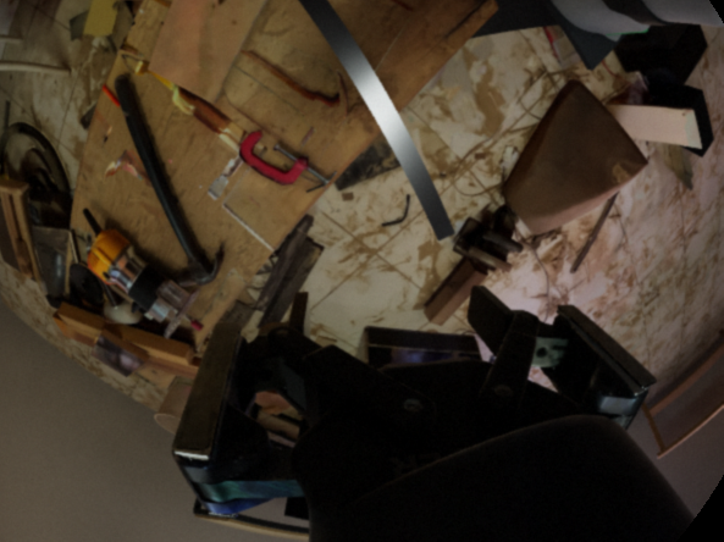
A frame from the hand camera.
Operator: how far should the hand go to the side and up or down to be in front of the red clamp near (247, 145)
Robot: 13.1 centimeters left, 9.4 centimeters up.
Operator: Sideways move to line up with the long metal ruler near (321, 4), please.
Robot: 4.1 centimeters left.
Operator: In this wrist-cam shot, is the yellow trim router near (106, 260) right of the fingers? (yes/no)
Robot: No.
Operator: You're looking through the wrist camera. How would you move to aim straight at the wooden board near (198, 10)?
Robot: 18.1 centimeters left, 26.1 centimeters up.
Operator: Please report the distance between the fingertips and the point at (394, 14).
Robot: ~29.8 centimeters.
